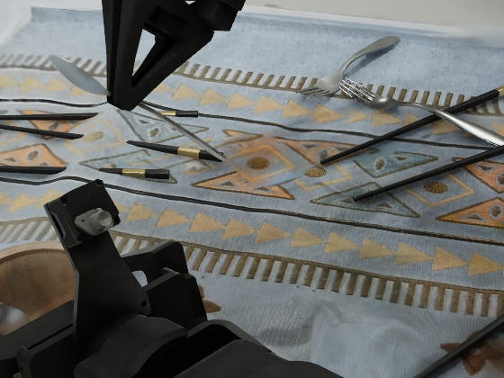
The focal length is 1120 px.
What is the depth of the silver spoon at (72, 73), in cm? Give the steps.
Actual span ~ 4.6 cm
Edges: (48, 57), (105, 95)
Apparent span = sqrt((105 - 48)**2 + (95 - 57)**2) = 69 px
Distance = focal length * actual span / apparent span = 1120 * 4.6 / 69 = 74.7 cm
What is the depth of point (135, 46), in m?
0.75
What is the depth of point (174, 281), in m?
0.60
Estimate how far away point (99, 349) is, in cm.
56.7
